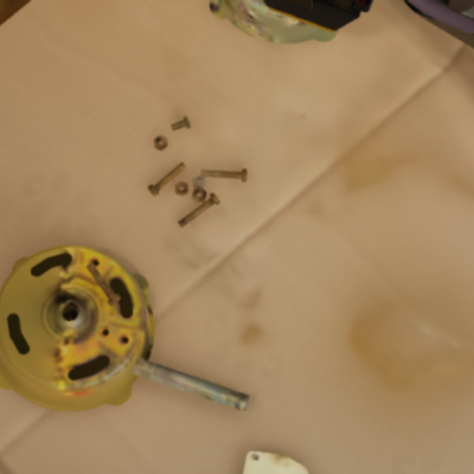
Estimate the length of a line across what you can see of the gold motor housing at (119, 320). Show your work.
Physical size ≈ 7.4 cm
Opposite edges: (119, 262), (119, 404)
Size in pixels = 404 − 262 = 142 px
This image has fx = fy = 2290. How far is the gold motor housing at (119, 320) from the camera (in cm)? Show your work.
Distance from the camera = focal length × physical size / size in pixels = 2290 × 7.4 / 142 = 119.3 cm
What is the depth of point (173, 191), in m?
1.192
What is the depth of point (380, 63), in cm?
122.1
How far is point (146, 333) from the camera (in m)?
1.154
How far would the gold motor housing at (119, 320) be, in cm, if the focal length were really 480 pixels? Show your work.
Distance from the camera = focal length × physical size / size in pixels = 480 × 7.4 / 142 = 25.0 cm
